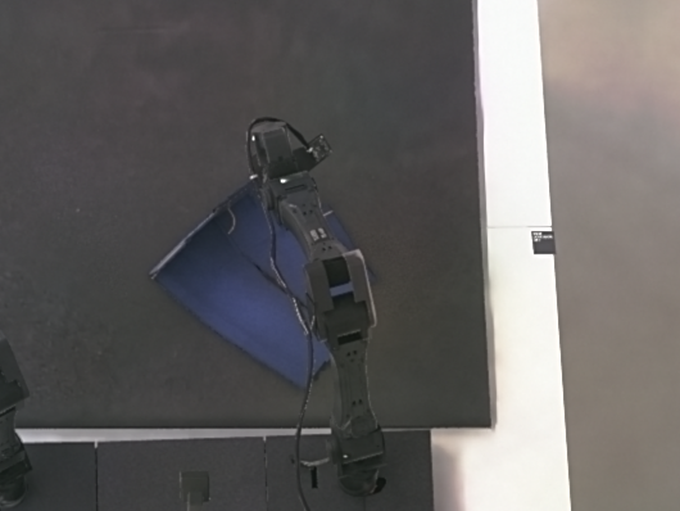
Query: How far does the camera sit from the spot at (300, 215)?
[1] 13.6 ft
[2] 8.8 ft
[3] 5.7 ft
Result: [1]
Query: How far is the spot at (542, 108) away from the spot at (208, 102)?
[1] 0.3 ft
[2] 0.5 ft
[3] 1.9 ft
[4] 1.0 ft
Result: [3]
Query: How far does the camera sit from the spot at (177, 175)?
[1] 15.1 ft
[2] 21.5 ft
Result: [1]
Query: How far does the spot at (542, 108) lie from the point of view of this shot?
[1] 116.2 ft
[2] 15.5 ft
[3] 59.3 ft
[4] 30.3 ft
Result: [2]
